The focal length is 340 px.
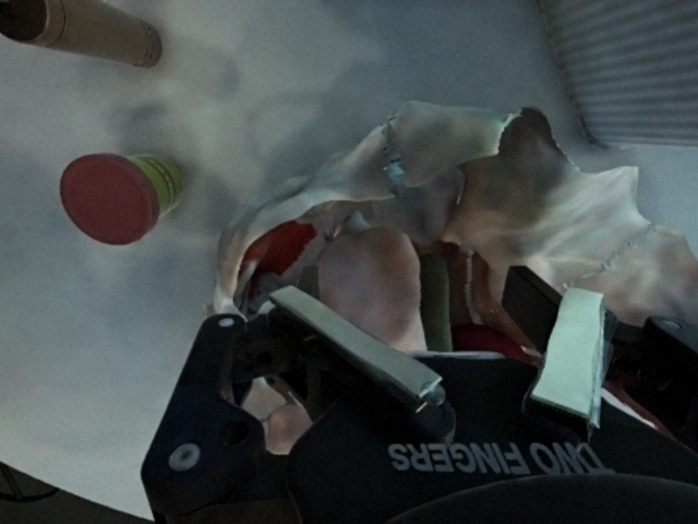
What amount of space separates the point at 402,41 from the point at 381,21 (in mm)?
16

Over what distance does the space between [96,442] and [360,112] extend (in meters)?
0.39

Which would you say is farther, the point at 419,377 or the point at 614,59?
the point at 614,59

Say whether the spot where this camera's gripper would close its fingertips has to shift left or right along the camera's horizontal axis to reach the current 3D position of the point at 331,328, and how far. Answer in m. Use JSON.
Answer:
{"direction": "left", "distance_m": 0.032}

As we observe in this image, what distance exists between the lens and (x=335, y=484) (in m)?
0.07

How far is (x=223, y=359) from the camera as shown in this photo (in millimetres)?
92

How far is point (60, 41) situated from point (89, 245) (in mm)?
160

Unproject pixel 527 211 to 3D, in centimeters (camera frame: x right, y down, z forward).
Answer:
(8.4, -2.4, 17.0)

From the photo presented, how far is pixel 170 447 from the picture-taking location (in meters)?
0.07

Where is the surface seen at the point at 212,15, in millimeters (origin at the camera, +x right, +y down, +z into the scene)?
(-78, -140, 191)

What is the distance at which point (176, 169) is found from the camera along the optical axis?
22.0cm

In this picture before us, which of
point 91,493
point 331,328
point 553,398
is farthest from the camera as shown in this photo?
point 91,493

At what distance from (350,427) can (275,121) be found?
0.630ft

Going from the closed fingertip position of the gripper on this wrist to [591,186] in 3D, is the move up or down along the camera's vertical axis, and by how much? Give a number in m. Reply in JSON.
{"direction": "up", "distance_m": 0.038}

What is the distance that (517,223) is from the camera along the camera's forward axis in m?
0.18

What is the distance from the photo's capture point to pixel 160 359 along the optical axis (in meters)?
0.29

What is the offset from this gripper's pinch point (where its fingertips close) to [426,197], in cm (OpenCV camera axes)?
(2.3, -4.7, 5.8)

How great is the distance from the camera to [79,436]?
0.32m

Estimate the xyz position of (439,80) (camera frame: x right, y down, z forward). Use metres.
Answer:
(0.053, -0.108, 0.208)

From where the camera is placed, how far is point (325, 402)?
0.10 meters

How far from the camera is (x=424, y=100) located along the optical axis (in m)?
0.21

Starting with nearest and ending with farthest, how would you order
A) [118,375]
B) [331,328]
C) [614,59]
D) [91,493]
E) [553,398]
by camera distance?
[553,398] → [331,328] → [614,59] → [118,375] → [91,493]

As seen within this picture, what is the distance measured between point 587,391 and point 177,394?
0.09 meters

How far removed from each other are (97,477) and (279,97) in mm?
424

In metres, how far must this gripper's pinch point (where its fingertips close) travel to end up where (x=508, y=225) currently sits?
0.06

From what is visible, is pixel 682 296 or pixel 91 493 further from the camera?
pixel 91 493

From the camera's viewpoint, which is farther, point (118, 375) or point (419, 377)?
point (118, 375)
